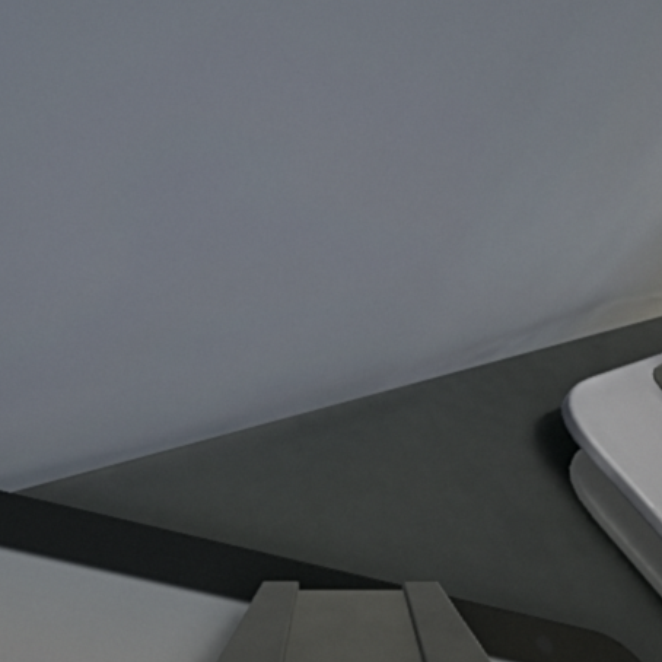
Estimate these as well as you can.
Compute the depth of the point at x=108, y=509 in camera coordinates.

4.2 inches.

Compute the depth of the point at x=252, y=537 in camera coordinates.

4.4 inches.

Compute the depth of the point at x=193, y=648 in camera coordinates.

3.5 inches.

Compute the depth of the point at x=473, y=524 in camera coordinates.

5.0 inches.

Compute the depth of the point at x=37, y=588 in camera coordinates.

3.5 inches.

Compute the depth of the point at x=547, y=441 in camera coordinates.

5.9 inches.

